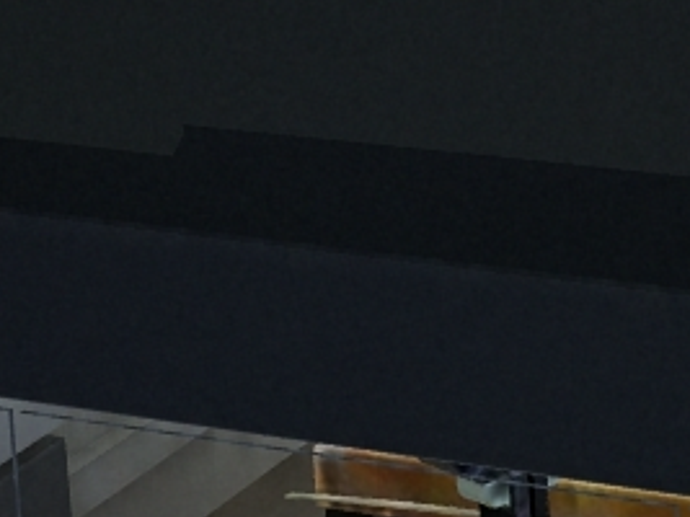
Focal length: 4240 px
### Estimate the distance between the camera and the spot at pixel (368, 513).
A) 3054 millimetres
B) 4665 millimetres
C) 2000 millimetres
D) 7125 millimetres
C) 2000 millimetres

### In this picture, how far from the camera is the spot at pixel (81, 308)?
A) 2355 millimetres
B) 1216 millimetres
C) 4563 millimetres
D) 628 millimetres
D) 628 millimetres

### how far away is the spot at pixel (637, 262) from the spot at pixel (81, 308)
A) 91 millimetres
B) 50 millimetres
A) 91 millimetres

### How far away does the spot at pixel (686, 68) sit from the point where this was shot?
A) 869 millimetres
B) 570 millimetres
B) 570 millimetres

### Under 800 millimetres from the camera, the spot at pixel (637, 262)?
A) No
B) Yes
B) Yes

### Tell me the distance from the viewpoint to the spot at pixel (311, 42).
A) 597 millimetres
B) 873 millimetres
A) 597 millimetres

### Give an estimate of the distance between the spot at pixel (686, 68) and the spot at pixel (368, 513).
A) 1438 millimetres
B) 2696 millimetres
C) 9485 millimetres
D) 5057 millimetres
A) 1438 millimetres

